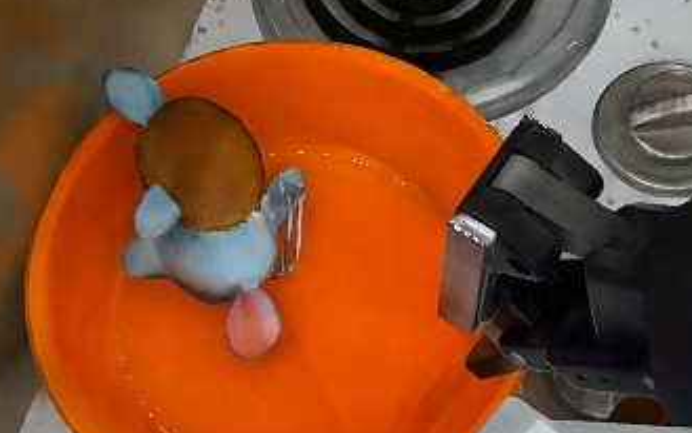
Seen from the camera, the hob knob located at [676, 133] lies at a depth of 55.8 centimetres.
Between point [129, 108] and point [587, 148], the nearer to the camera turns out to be point [129, 108].
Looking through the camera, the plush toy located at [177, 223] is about 52.0 centimetres away.
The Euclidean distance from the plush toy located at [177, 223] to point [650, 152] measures 16.7 centimetres.
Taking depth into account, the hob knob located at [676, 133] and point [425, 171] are 9.3 centimetres apart.
